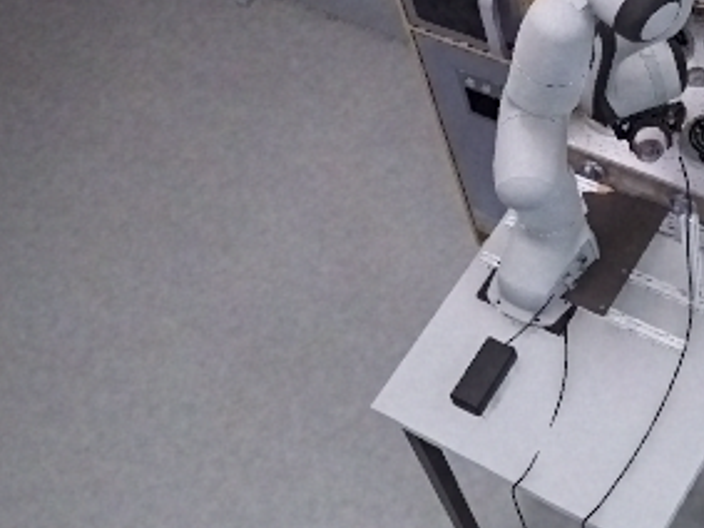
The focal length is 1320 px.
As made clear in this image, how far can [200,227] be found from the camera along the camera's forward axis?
3.398m

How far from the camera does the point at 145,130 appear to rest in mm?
3627

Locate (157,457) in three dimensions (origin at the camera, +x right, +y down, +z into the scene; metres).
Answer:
(-0.437, 0.438, 3.069)

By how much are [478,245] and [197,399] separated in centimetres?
74.9

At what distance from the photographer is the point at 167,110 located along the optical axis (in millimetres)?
3646

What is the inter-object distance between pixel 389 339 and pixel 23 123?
52.02 inches

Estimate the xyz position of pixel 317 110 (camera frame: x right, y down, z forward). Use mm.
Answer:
(-89, -402, 3511)

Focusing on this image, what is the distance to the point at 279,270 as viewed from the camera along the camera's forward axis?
10.706ft

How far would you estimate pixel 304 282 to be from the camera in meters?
3.224

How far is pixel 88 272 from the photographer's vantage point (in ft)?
11.195

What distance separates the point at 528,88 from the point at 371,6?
5.497 ft

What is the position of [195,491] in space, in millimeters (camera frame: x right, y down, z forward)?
(-345, 506, 2995)

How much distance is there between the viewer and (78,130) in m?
3.689

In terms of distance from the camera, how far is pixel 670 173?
94.22 inches

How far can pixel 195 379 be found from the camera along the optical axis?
315.6 cm
